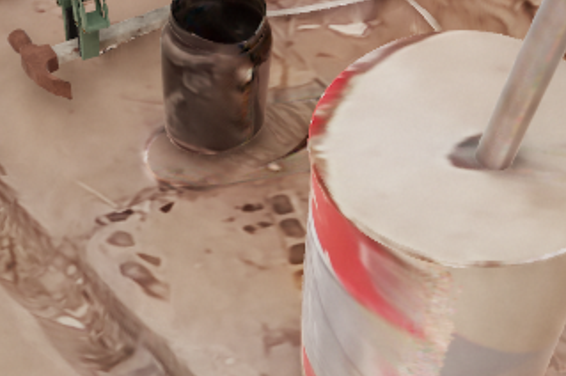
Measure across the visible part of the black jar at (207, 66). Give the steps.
True size ≈ 12.5 cm
Opposite edges: (161, 66), (271, 66)
Size in the image = 271 - 161 = 110 px
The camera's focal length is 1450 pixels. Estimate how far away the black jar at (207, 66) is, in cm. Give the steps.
Distance = focal length · true size / size in the image = 1450 · 12.5 / 110 = 164.8 cm
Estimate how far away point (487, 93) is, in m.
1.29
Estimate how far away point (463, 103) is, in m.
1.28
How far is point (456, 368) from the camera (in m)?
1.28
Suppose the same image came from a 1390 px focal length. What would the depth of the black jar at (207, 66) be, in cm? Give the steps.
Distance = focal length · true size / size in the image = 1390 · 12.5 / 110 = 158.0 cm
